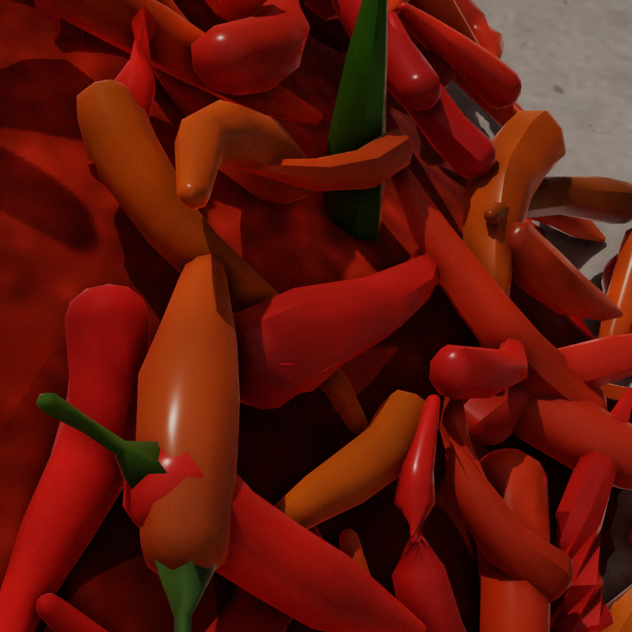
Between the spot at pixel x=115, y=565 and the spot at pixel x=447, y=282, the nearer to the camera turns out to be the spot at pixel x=115, y=565.
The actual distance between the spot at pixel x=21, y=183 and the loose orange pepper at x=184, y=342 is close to 3.6 inches.
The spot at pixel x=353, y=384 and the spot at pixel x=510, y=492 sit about 2.3 inches from each other.
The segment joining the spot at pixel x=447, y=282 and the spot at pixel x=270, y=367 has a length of 4.0 inches.
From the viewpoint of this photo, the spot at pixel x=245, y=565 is 9.9 inches away.
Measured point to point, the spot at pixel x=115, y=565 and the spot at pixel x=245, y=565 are 1.6 inches apart.
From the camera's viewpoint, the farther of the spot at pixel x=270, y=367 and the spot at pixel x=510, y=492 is the spot at pixel x=510, y=492.
